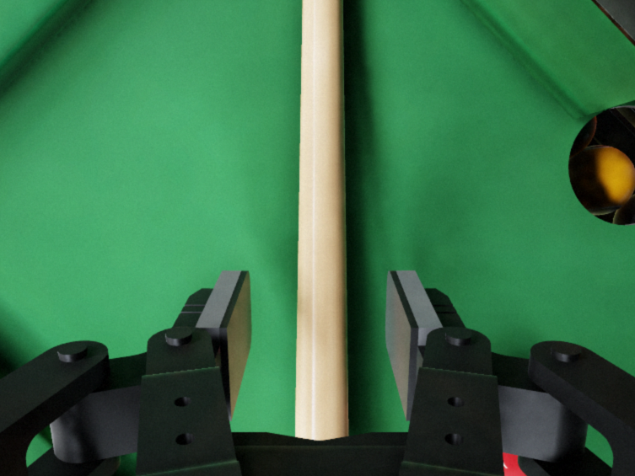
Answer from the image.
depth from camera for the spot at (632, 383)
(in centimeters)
10.2 centimeters
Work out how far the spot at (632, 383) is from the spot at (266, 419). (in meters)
0.111 meters
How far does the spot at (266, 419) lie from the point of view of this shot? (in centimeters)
18.4 centimeters
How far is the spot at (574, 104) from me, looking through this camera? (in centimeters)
17.0 centimeters
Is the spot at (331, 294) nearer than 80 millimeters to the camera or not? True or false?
False
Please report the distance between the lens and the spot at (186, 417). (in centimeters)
8.4 centimeters
